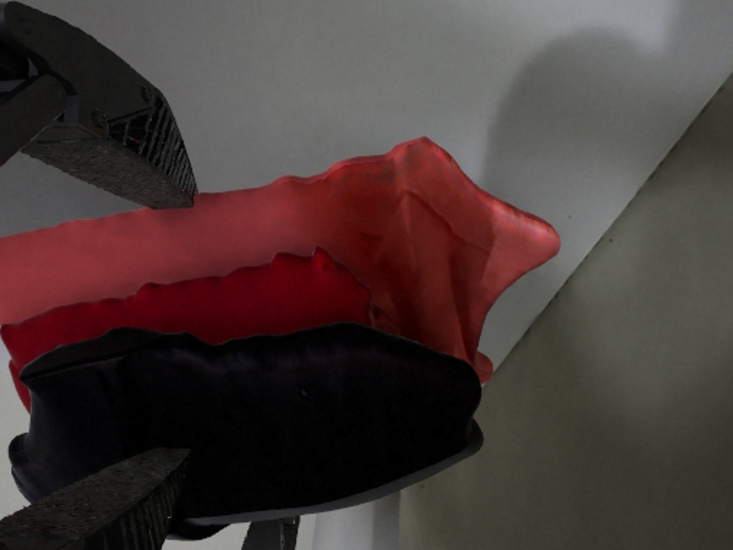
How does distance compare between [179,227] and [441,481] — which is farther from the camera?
[441,481]

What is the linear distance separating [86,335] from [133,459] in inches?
2.20

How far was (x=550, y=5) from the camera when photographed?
0.169 metres

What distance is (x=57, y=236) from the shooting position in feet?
0.617

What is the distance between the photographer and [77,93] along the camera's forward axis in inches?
4.23

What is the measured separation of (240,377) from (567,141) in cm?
17.2

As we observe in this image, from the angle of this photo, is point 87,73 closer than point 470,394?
Yes

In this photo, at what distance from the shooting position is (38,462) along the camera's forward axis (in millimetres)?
180

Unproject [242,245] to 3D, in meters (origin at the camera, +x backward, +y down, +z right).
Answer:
(-0.172, -0.011, -0.046)

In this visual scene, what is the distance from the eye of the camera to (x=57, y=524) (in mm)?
112

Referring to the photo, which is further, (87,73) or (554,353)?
(554,353)

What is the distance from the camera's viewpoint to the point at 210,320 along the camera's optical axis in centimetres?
17.0

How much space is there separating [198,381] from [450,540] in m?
0.327

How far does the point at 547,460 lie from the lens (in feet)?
0.907

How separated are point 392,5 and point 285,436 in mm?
163

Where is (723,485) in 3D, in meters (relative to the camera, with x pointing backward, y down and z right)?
(-0.171, 0.078, 0.132)

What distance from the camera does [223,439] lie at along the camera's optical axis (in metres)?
0.167
